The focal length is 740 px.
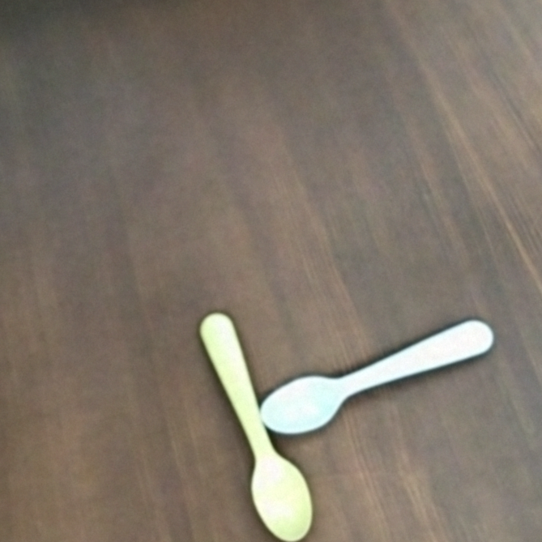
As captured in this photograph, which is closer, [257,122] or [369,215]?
[369,215]

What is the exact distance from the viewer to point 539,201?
0.53 meters

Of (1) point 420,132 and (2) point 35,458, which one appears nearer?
(2) point 35,458

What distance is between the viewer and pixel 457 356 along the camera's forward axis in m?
0.48

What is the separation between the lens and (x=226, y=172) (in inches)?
22.15

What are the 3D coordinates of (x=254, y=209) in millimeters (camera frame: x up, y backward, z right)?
(45, -547, -12)

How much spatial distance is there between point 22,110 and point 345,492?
0.40 m

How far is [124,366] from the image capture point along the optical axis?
505mm

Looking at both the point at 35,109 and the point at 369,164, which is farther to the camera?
the point at 35,109

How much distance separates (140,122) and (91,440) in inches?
9.94

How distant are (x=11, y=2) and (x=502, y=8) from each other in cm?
41.5

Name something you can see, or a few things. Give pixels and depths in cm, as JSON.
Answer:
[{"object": "yellow spoon", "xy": [272, 491], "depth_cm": 45.8}]

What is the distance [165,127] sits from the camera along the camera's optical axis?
0.59 meters

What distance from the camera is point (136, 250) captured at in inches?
21.34

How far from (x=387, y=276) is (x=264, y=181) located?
11.9cm

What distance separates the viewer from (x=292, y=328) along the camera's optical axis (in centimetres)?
50.5

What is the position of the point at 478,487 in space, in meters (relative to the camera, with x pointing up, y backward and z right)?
(-0.132, -0.450, 0.127)

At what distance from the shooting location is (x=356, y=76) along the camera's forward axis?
588mm
